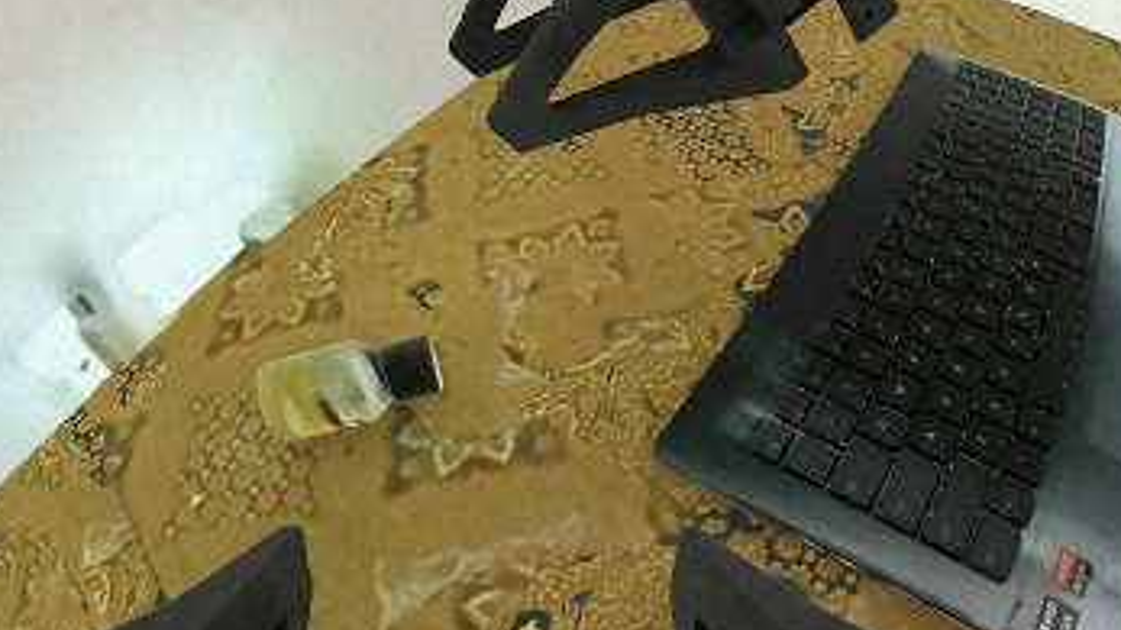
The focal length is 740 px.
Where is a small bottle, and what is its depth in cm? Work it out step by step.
Position in the image: (327, 405)
Opposite edges: (262, 407), (383, 374)
Apparent size = √((383 - 262)² + (407 - 374)²) = 125 px
Actual size ≈ 4.8 cm
Distance = focal length · actual size / apparent size = 740 · 4.8 / 125 = 28.4 cm
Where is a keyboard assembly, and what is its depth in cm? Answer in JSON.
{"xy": [1070, 353], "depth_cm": 24.1}
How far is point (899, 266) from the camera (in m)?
0.287
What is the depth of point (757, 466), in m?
0.243
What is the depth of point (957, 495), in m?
0.216
